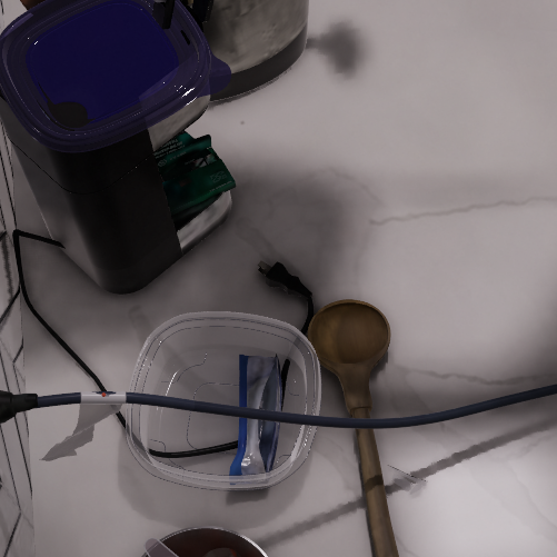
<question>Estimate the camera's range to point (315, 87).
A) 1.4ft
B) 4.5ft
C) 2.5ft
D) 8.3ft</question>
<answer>B</answer>
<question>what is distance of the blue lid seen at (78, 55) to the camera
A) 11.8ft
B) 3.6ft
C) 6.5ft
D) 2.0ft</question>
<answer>B</answer>
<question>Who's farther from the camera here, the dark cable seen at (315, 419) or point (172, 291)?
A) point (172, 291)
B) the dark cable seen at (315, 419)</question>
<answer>A</answer>
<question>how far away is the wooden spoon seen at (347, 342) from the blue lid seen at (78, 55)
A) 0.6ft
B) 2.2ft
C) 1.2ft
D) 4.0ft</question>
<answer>C</answer>
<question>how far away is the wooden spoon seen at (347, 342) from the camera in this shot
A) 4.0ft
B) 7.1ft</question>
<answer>A</answer>
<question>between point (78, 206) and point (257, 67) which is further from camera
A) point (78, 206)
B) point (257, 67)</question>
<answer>B</answer>
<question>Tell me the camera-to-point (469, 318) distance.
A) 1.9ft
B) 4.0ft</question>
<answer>B</answer>
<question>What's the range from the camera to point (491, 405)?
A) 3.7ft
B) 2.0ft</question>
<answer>A</answer>
